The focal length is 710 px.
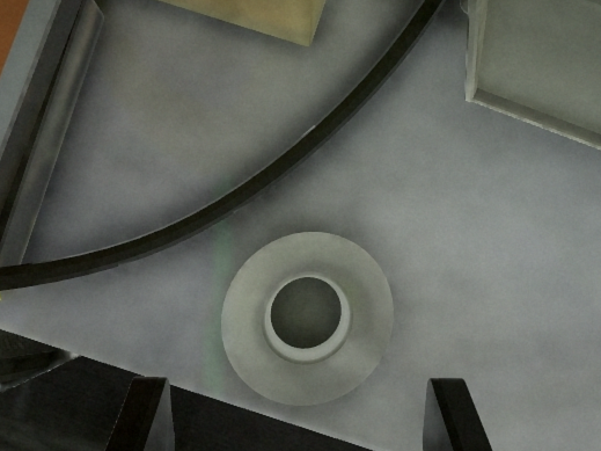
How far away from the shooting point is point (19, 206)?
0.650ft

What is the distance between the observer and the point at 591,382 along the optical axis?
208 mm

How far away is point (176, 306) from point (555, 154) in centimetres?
12.3

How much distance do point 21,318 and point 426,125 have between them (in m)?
0.14

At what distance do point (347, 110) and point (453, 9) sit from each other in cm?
4.7

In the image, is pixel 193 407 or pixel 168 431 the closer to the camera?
pixel 168 431

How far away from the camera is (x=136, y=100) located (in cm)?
21.9

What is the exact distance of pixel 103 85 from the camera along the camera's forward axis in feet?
0.72

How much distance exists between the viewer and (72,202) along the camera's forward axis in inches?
8.47

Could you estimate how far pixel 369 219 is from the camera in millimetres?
214

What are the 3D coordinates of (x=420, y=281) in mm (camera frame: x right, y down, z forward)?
(36, 17, 212)

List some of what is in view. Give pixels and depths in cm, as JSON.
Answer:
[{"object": "white spool", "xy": [314, 379], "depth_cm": 17.5}]

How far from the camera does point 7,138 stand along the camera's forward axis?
18.0 centimetres

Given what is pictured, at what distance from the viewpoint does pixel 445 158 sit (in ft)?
0.71

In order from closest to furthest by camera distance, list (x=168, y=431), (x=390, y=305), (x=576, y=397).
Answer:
(x=168, y=431) → (x=390, y=305) → (x=576, y=397)

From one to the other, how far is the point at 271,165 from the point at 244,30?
0.04 metres

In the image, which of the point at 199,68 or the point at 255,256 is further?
the point at 199,68

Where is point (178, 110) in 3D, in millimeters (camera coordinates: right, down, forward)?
(-37, -35, 219)
